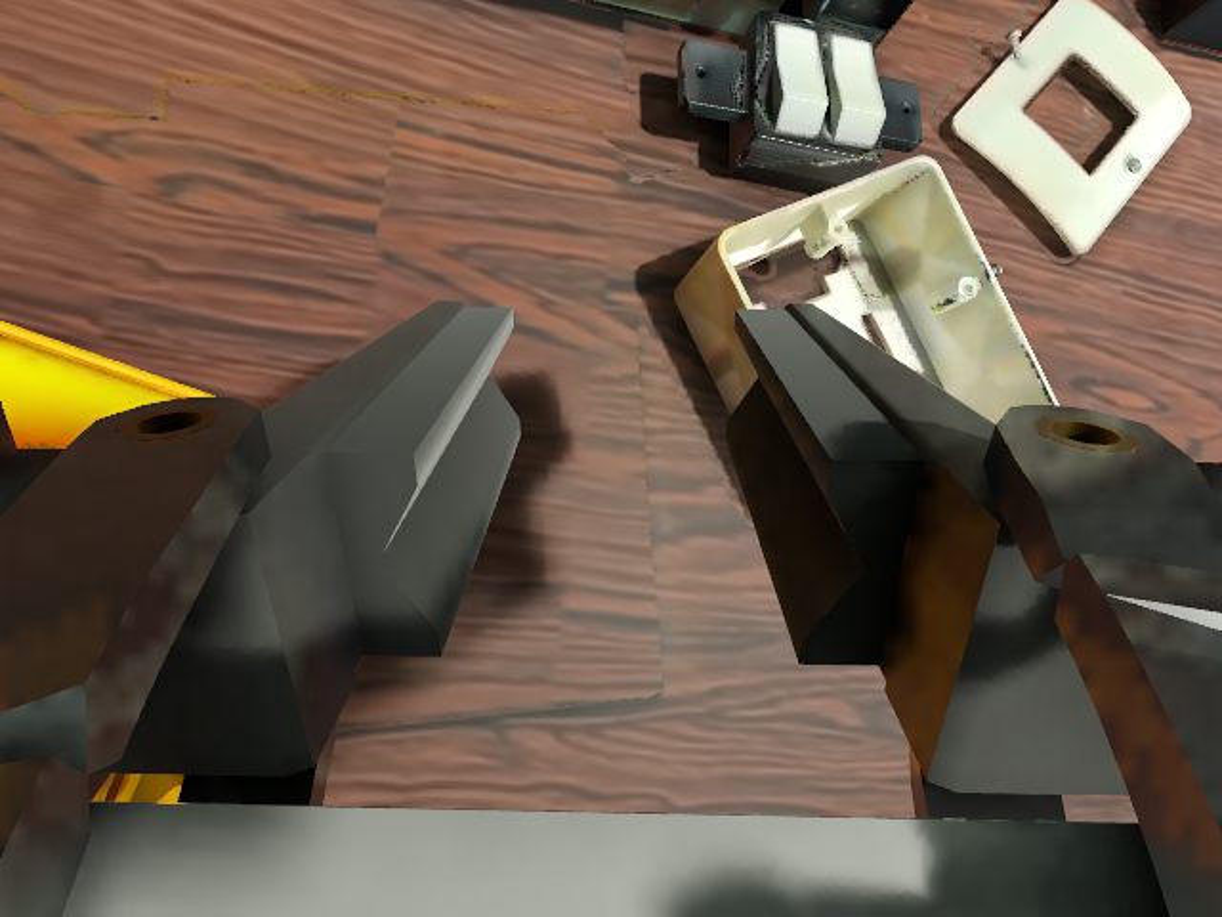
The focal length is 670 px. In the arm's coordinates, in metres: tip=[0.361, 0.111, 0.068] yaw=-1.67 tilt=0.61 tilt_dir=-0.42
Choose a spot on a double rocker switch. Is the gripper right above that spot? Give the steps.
Double rocker switch: at (797, 92)
Spot straight below the gripper: (563, 444)
Error right in the image ~ 0.053 m
Error up in the image ~ 0.089 m
Image right, in the arm's axes = (cos(yaw), sin(yaw)) = (cos(-1.67), sin(-1.67)) = (-0.099, -0.995)
Image up, in the arm's axes = (-sin(yaw), cos(yaw)) = (0.995, -0.099)
Move = error right * image right + error up * image up = 0.053 * (-0.099, -0.995) + 0.089 * (0.995, -0.099) = (0.083, -0.062) m
New position = tip + move = (0.361, 0.111) + (0.083, -0.062) = (0.444, 0.049) m
Length of the move = sqrt(0.083**2 + (-0.062)**2) = 0.104 m
Lined up (within 0.02 m)? 0.104 >= 0.02, so no
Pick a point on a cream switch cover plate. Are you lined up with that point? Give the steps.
Cream switch cover plate: at (1007, 132)
Spot straight below the gripper: (563, 444)
Error right in the image ~ 0.137 m
Error up in the image ~ 0.104 m
Image right, in the arm's axes = (cos(yaw), sin(yaw)) = (cos(-1.67), sin(-1.67)) = (-0.099, -0.995)
Image up, in the arm's axes = (-sin(yaw), cos(yaw)) = (0.995, -0.099)
Move = error right * image right + error up * image up = 0.137 * (-0.099, -0.995) + 0.104 * (0.995, -0.099) = (0.090, -0.147) m
New position = tip + move = (0.361, 0.111) + (0.090, -0.147) = (0.451, -0.036) m
Length of the move = sqrt(0.090**2 + (-0.147)**2) = 0.172 m
Lined up (within 0.02 m)? 0.172 >= 0.02, so no
